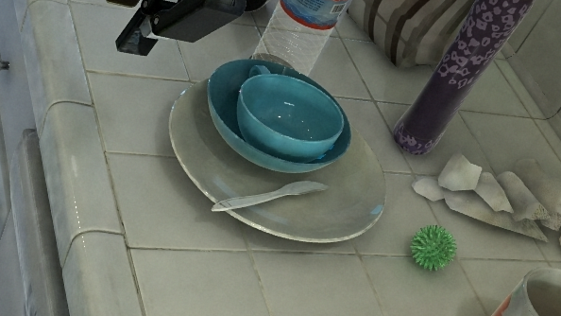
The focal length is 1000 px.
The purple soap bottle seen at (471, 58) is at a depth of 99.1cm.
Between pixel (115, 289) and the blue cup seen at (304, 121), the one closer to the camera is pixel (115, 289).
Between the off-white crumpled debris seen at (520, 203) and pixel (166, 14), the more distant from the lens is the off-white crumpled debris seen at (520, 203).
